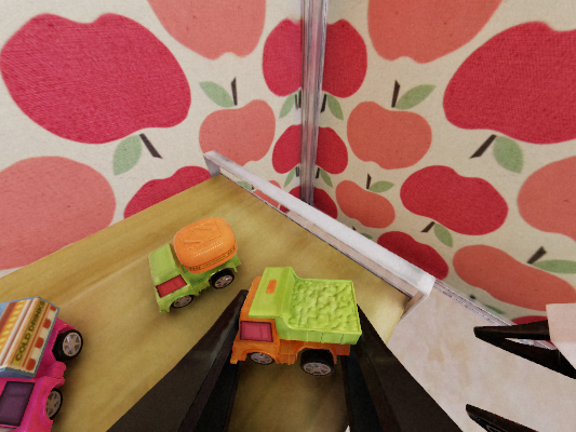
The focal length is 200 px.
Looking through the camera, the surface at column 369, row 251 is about 4.3 in away.
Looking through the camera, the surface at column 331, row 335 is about 2.6 in away.
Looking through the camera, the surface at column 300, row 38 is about 17.0 in away.
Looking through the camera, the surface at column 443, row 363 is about 13.9 in away.
